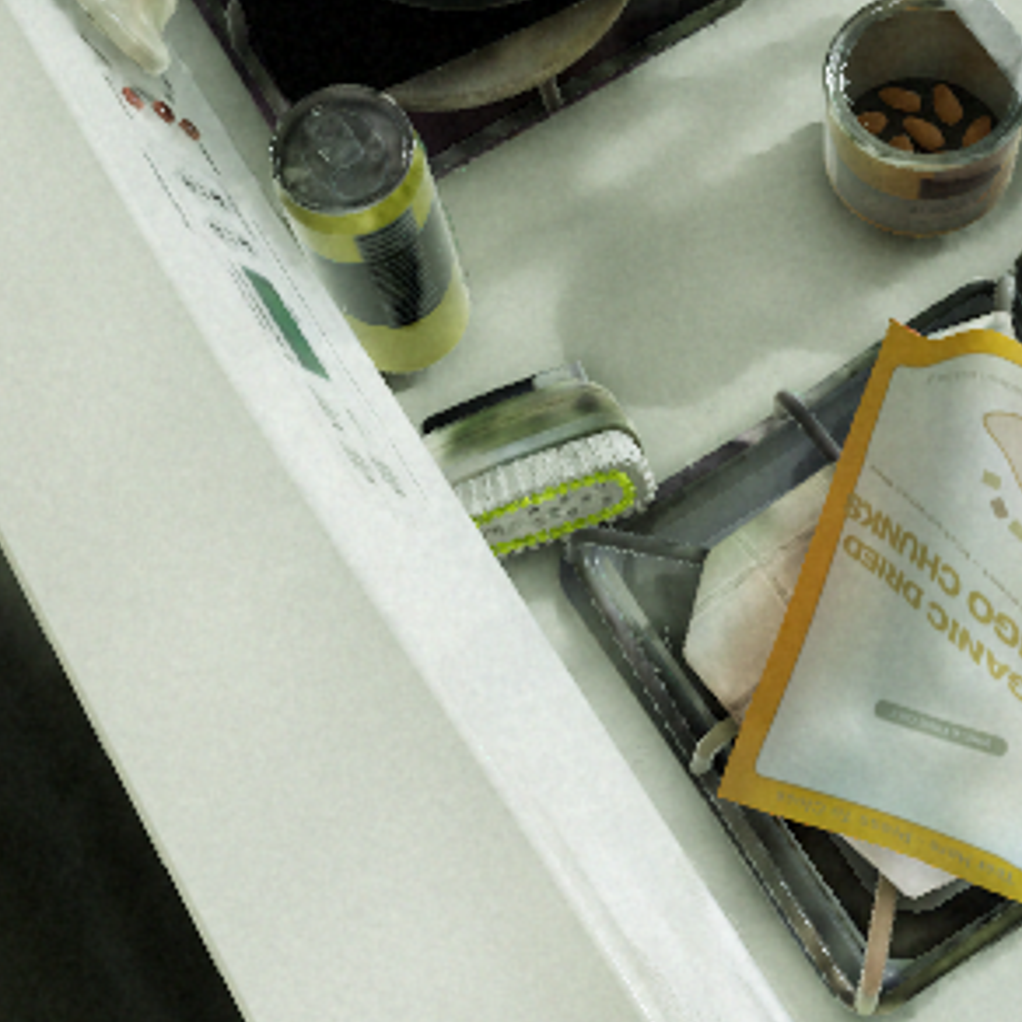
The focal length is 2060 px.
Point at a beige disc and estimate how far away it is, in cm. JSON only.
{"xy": [579, 33], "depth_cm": 87.6}
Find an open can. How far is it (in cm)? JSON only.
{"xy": [887, 190], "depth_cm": 84.4}
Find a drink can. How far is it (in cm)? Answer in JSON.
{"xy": [355, 145], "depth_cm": 74.6}
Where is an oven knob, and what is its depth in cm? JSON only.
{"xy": [138, 1], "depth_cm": 68.9}
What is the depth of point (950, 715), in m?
0.701
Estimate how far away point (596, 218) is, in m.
0.893
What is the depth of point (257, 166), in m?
0.916
